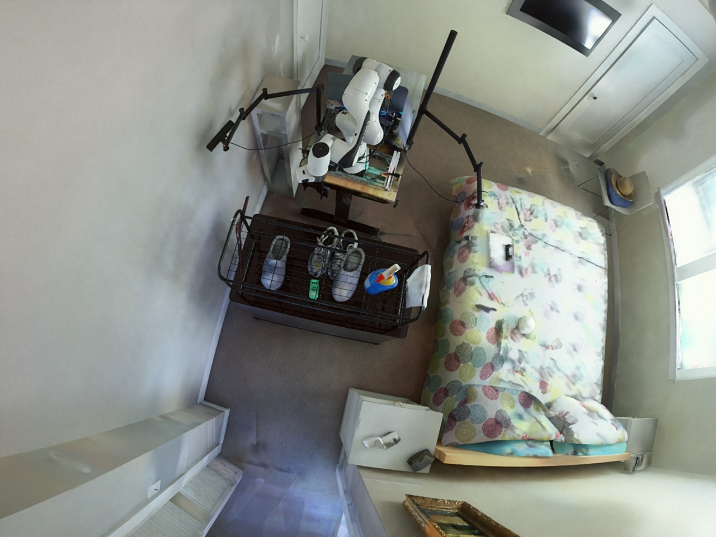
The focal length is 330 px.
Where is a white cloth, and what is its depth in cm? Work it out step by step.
Pixel: (423, 276)
Endpoints: (415, 306), (419, 266)
Span in the image = sqrt((419 - 415)^2 + (306 - 266)^2) = 40 px
Real span ≈ 16.1 cm
Depth = focal length * real span / span in the image = 330 * 16.1 / 40 = 132.8 cm
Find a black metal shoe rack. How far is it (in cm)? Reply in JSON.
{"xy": [408, 321], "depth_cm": 135.2}
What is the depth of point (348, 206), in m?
2.149
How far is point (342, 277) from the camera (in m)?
1.411
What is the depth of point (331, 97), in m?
1.698
